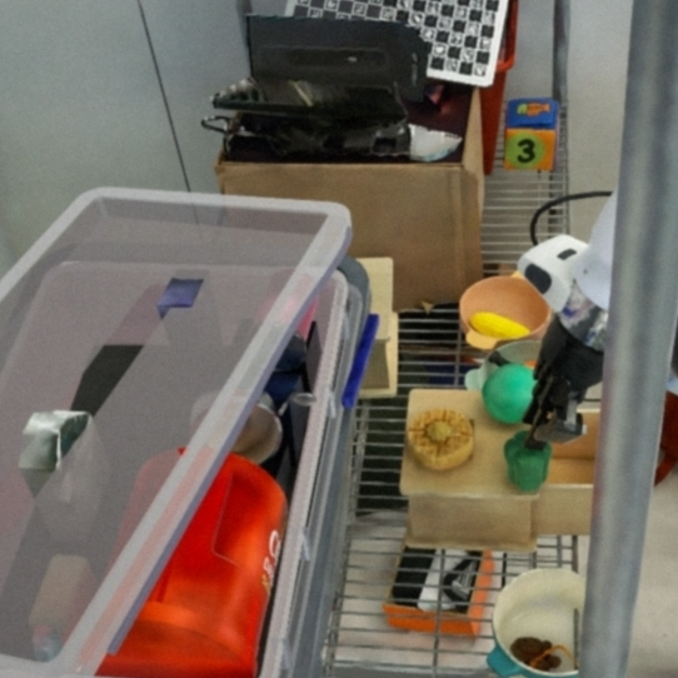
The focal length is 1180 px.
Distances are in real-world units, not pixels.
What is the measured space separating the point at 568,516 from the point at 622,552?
0.813m

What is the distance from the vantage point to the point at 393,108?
1530 millimetres

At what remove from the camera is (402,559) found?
70.23 inches

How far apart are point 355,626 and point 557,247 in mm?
858

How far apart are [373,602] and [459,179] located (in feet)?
2.213

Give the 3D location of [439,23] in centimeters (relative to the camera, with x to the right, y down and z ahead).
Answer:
(13.9, -43.7, 163.5)

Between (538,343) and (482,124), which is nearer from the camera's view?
(538,343)

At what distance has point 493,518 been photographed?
130.8 cm

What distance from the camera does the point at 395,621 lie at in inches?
68.83

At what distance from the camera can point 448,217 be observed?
1548 millimetres

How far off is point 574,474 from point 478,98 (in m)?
0.569

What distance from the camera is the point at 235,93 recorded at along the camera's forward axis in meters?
1.551

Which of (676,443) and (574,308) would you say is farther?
(676,443)

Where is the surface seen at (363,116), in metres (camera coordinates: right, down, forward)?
(0.032, -0.287, 1.530)

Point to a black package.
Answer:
(337,83)

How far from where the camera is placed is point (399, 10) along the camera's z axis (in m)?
1.640

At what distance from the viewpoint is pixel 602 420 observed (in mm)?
465

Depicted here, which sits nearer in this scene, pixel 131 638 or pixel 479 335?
pixel 131 638
